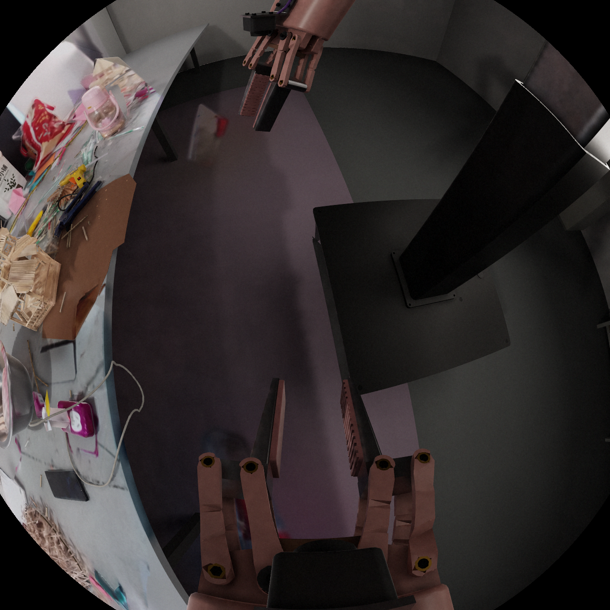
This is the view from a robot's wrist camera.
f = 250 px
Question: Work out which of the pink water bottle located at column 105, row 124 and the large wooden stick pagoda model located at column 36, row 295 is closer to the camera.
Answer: The large wooden stick pagoda model

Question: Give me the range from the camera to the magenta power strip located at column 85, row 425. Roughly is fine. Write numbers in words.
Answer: Twenty-eight centimetres

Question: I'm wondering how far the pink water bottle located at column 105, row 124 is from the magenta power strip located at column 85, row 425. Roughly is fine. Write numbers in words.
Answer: Ninety centimetres

